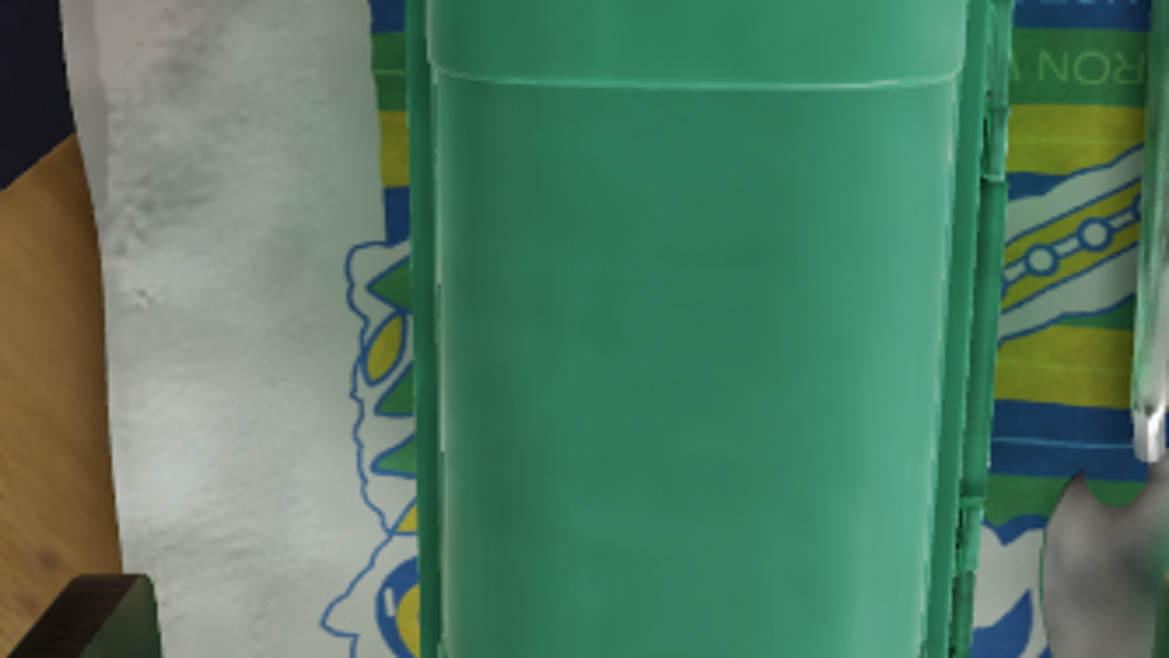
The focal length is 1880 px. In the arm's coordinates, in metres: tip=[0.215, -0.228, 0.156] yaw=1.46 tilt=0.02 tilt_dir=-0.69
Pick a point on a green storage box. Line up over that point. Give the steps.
Green storage box: pixel (726, 393)
Spot straight below the gripper: (672, 410)
Offset right in the image: about 0.007 m
Offset up in the image: about 0.003 m
Image right, in the arm's axes = (cos(yaw), sin(yaw)) = (cos(1.46), sin(1.46)) = (0.111, 0.994)
Image up, in the arm's axes = (-sin(yaw), cos(yaw)) = (-0.994, 0.111)
Move = offset right * image right + offset up * image up = 0.007 * (0.111, 0.994) + 0.003 * (-0.994, 0.111) = (-0.002, 0.007) m
Goal = tip + move = (0.215, -0.228) + (-0.002, 0.007) = (0.213, -0.221) m
Length of the move = sqrt((-0.002)^2 + 0.007^2) = 0.007 m
Already lined up (within 0.02 m)? 0.007 < 0.02, so yes
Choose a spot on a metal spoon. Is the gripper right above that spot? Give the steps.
Metal spoon: pixel (1086, 624)
Spot straight below the gripper: (672, 410)
Offset right in the image: about 0.072 m
Offset up in the image: about -0.067 m
Image right, in the arm's axes = (cos(yaw), sin(yaw)) = (cos(1.46), sin(1.46)) = (0.111, 0.994)
Image up, in the arm's axes = (-sin(yaw), cos(yaw)) = (-0.994, 0.111)
Move = offset right * image right + offset up * image up = 0.072 * (0.111, 0.994) + (-0.067) * (-0.994, 0.111) = (0.075, 0.064) m
Goal = tip + move = (0.215, -0.228) + (0.075, 0.064) = (0.290, -0.164) m
Length of the move = sqrt(0.075^2 + 0.064^2) = 0.099 m
Lined up (within 0.02 m)? 0.099 >= 0.02, so no
